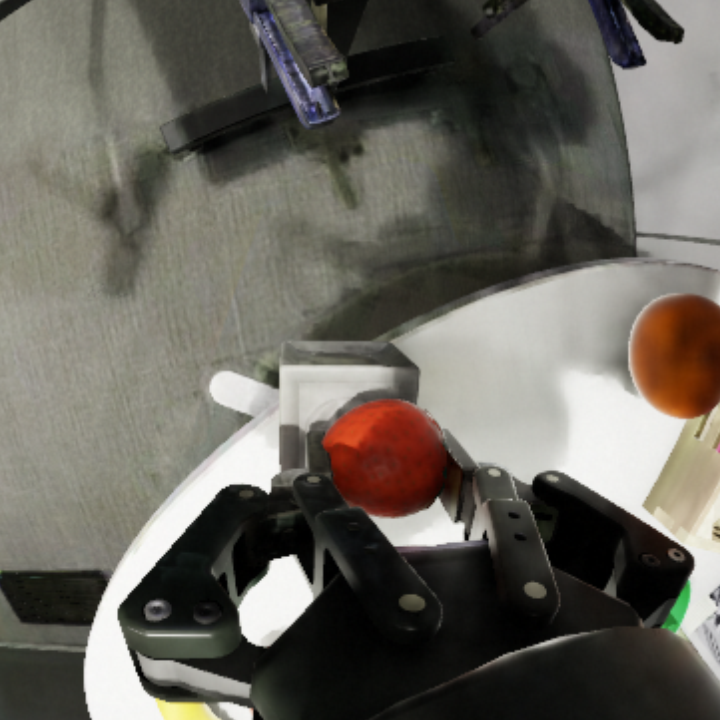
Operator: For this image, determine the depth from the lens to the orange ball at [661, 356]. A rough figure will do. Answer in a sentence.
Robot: From where the picture was taken, the orange ball at [661, 356] is about 20 centimetres away.
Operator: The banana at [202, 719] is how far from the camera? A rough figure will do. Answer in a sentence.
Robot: Seen from the camera, the banana at [202, 719] lies at a depth of 25 centimetres.
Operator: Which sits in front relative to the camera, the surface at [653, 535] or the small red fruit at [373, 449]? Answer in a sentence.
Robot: Between the surface at [653, 535] and the small red fruit at [373, 449], the one that comes first in depth is the surface at [653, 535].
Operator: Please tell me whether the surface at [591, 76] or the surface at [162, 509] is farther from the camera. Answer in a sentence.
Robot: Of the two, the surface at [591, 76] and the surface at [162, 509], the farther is the surface at [591, 76].
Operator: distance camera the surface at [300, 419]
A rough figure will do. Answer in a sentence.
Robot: The picture puts the surface at [300, 419] at a depth of 18 centimetres.
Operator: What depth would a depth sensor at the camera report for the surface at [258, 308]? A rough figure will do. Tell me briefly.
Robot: The surface at [258, 308] sits 93 centimetres from the camera.
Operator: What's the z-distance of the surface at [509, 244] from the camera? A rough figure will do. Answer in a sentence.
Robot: Along the camera's viewing axis, the surface at [509, 244] is 99 centimetres out.
